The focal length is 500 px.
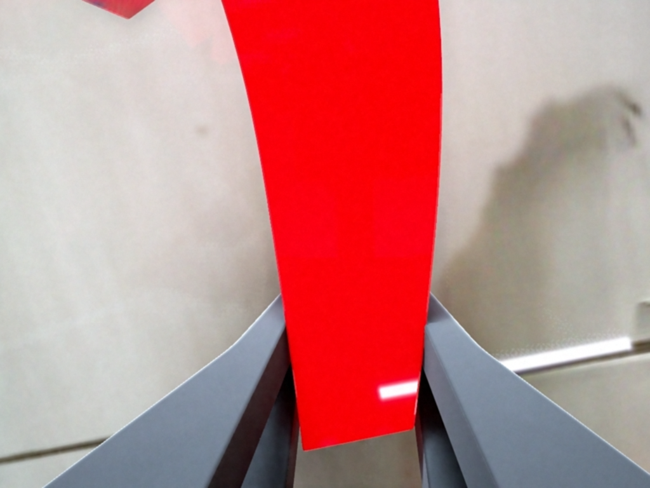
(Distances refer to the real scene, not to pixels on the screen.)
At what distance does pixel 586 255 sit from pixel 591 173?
0.080 ft

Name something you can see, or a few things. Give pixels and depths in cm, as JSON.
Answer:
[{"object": "red curved block", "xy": [371, 201], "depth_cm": 8.5}]

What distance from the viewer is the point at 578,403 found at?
0.530 feet

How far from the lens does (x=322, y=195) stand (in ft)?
0.280

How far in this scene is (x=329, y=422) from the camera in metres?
0.096

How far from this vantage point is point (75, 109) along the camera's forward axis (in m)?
0.149

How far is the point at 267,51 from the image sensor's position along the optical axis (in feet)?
0.264

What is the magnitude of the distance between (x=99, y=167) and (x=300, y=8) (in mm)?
100

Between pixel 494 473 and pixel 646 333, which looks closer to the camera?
pixel 494 473

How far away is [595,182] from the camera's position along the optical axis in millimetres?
145

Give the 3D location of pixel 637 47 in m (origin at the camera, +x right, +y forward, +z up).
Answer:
(0.085, 0.137, 0.053)

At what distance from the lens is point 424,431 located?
0.099 metres

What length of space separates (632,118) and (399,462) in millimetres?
128

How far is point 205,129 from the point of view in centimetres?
14.9

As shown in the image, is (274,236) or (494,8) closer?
(274,236)

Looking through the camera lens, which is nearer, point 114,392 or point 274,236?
point 274,236

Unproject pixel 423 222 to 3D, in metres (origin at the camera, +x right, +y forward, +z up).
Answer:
(0.017, 0.085, 0.004)

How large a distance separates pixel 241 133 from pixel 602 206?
0.354 ft
